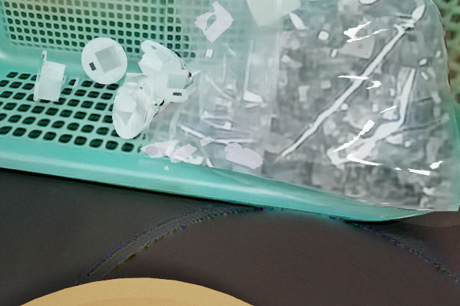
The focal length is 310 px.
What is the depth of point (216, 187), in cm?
17.8
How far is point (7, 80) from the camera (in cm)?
24.6
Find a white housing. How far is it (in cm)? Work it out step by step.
Pixel: (126, 112)
Edges: (114, 127), (146, 92)
Apparent span = √((146 - 114)² + (127 - 92)²) = 47 px
Physical span ≈ 3.2 cm
Distance from the camera = focal length × physical span / apparent span = 310 × 3.2 / 47 = 21.1 cm
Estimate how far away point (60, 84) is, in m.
0.218
